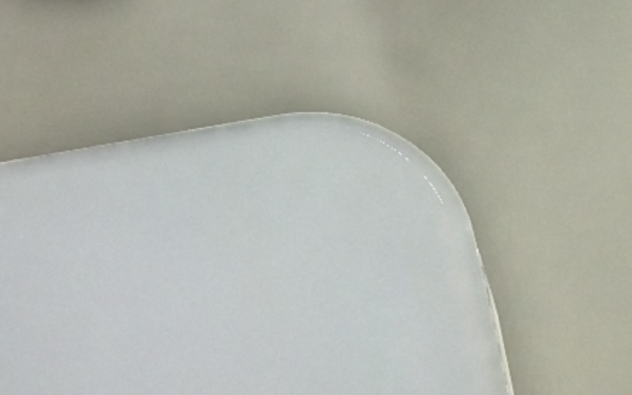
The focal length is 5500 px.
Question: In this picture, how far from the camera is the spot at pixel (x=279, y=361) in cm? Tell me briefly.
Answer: Looks like 57.7 cm.

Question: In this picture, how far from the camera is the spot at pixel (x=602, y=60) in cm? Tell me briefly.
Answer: Looks like 62.2 cm.

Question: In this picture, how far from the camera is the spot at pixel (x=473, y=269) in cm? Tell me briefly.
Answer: Looks like 58.2 cm.

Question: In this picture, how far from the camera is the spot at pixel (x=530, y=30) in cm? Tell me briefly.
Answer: Looks like 62.4 cm.

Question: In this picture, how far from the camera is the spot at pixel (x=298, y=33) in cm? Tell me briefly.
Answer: Looks like 62.4 cm.

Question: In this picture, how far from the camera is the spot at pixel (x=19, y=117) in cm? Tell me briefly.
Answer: Looks like 62.1 cm.

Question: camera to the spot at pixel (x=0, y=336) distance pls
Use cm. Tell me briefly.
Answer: It's about 57.9 cm away.

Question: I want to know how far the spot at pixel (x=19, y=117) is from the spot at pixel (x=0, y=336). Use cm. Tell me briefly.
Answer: I'd say 4.8 cm.

